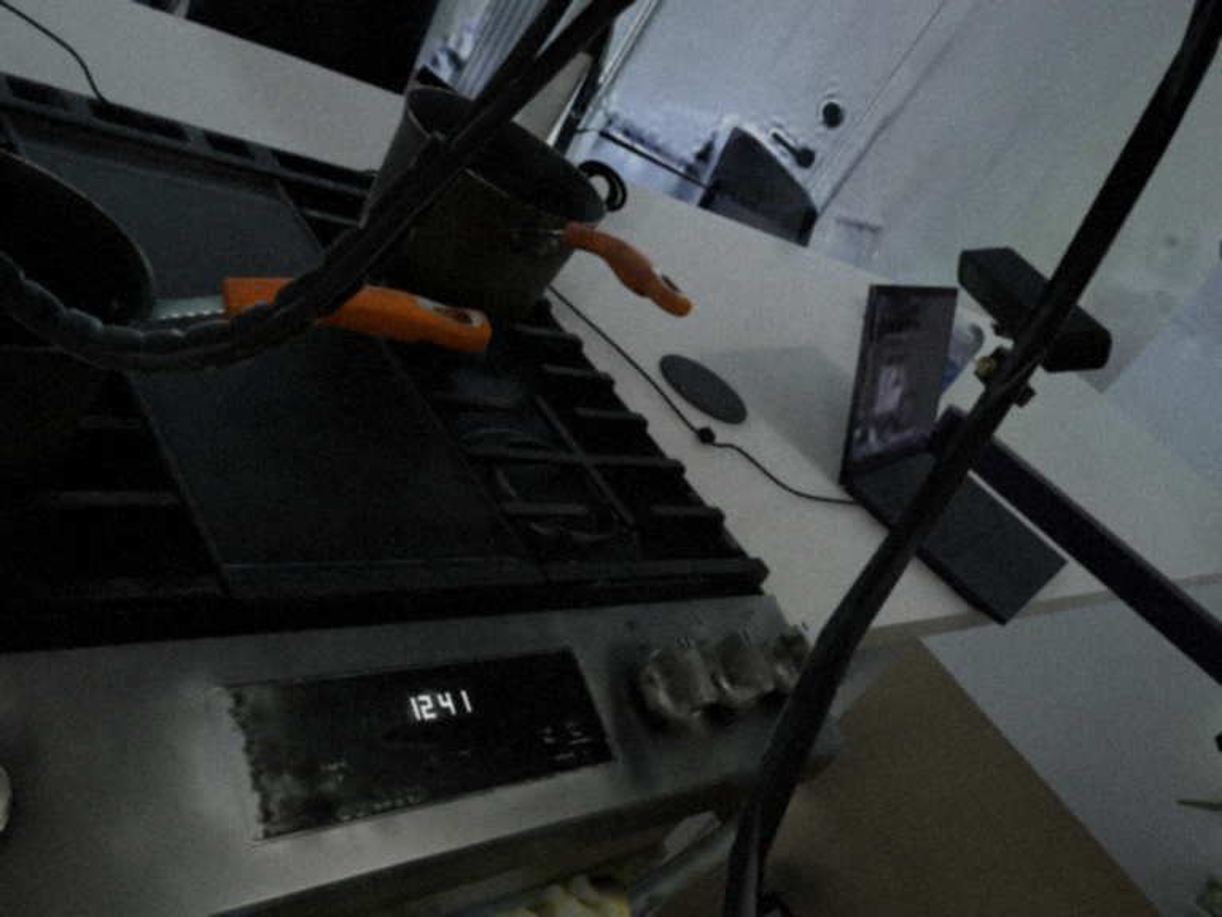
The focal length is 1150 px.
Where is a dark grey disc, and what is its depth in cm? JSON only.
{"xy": [724, 408], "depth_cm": 123.3}
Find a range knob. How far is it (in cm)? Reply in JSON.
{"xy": [742, 672], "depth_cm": 81.3}
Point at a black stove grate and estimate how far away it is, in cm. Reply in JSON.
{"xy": [747, 572], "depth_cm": 92.4}
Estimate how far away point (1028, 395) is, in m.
0.869
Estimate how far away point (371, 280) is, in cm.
104.6
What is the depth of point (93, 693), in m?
0.524
